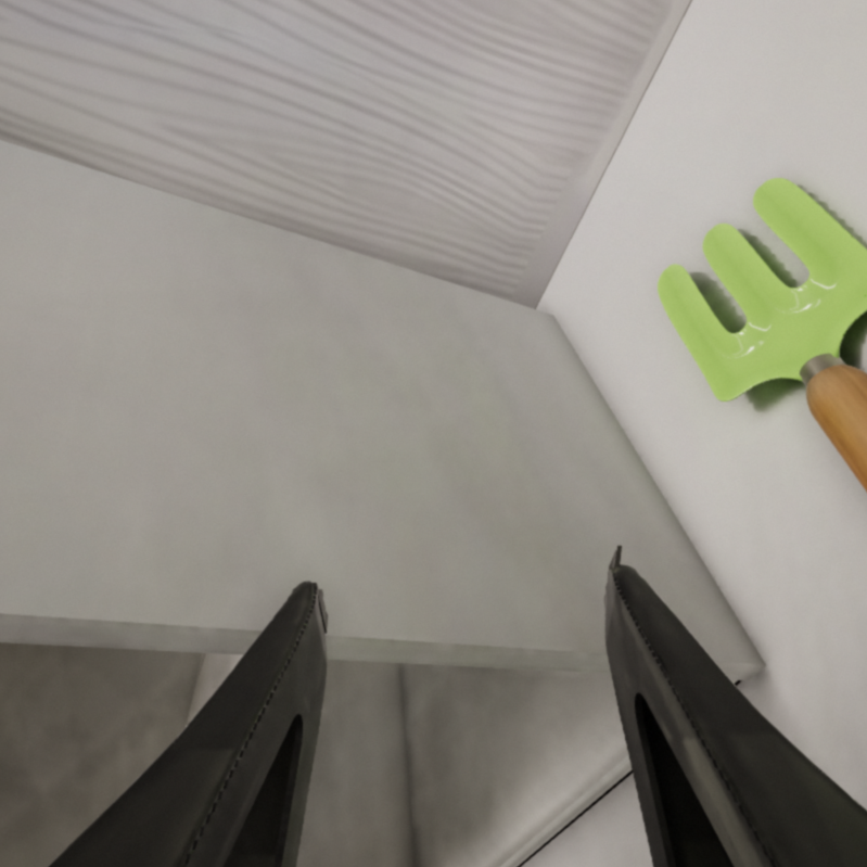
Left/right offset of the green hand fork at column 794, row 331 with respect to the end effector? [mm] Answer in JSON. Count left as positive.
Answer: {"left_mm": -126}
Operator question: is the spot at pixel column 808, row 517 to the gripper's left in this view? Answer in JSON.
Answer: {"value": false}
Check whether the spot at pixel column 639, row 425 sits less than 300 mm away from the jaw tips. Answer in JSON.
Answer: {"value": true}
